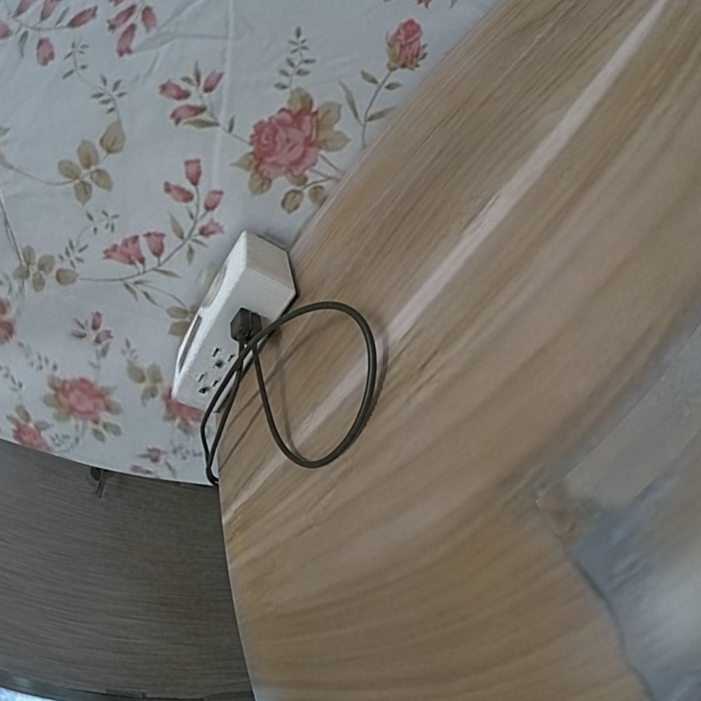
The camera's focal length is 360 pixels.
Q1. checking depth order, pixel (316, 371) or pixel (126, 455) nearer the camera? Answer in a sentence.
A1. Pixel (316, 371) is nearer the lens.

Q2. checking depth order, pixel (328, 285) or the black power cord at (269, 329) nearer the camera? Answer in a sentence.
A2. The black power cord at (269, 329) is nearer the lens.

Q3. checking depth order, pixel (267, 641) or pixel (185, 97) nearer the camera? Answer in a sentence.
A3. Pixel (267, 641) is nearer the lens.

